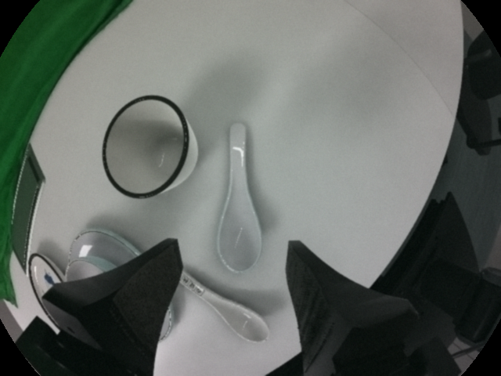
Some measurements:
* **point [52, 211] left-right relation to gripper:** left
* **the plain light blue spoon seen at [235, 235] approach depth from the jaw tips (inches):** 3.2
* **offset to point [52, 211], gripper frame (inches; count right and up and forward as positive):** [-12.3, -1.2, 3.6]
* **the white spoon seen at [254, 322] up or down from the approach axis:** down
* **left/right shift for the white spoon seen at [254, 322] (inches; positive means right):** 0.6
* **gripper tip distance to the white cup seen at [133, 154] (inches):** 5.2
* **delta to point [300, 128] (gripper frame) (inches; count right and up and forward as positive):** [2.5, 2.7, 4.6]
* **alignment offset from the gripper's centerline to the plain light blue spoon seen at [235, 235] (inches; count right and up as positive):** [-0.2, -1.4]
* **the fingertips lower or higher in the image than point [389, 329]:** higher
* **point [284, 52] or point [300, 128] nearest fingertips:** point [300, 128]
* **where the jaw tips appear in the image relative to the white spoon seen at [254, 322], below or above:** above
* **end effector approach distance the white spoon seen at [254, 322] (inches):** 2.0
